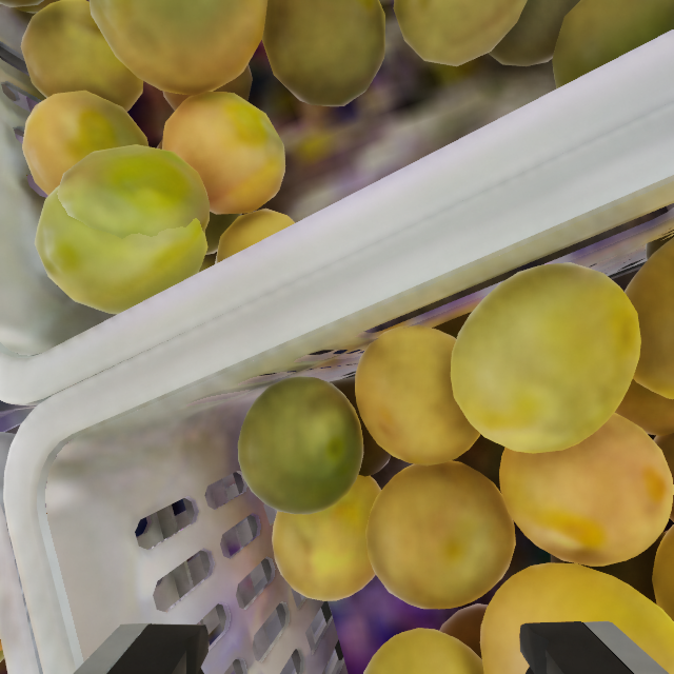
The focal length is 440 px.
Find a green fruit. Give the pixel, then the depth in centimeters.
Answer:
(312, 444), 17.2 centimeters

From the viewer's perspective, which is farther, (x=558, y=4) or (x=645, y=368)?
(x=558, y=4)

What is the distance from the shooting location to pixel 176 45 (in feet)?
0.51

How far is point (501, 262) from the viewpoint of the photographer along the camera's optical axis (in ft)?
0.36

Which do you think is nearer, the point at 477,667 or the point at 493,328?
the point at 493,328

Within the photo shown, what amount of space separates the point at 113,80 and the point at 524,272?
20.6cm

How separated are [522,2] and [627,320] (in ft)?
0.45

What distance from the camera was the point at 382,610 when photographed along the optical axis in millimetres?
240

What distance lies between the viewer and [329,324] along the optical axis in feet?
0.36

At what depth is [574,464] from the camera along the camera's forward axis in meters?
0.14

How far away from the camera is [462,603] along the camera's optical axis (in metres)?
0.17

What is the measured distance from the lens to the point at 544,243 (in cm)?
10.6

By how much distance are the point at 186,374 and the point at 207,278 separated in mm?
27

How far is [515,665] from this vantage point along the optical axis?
12.4 centimetres

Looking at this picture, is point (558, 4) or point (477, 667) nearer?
point (477, 667)

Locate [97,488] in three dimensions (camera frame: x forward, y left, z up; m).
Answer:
(0.159, 0.087, -0.055)

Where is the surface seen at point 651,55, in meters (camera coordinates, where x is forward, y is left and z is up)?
(0.089, -0.064, 0.057)
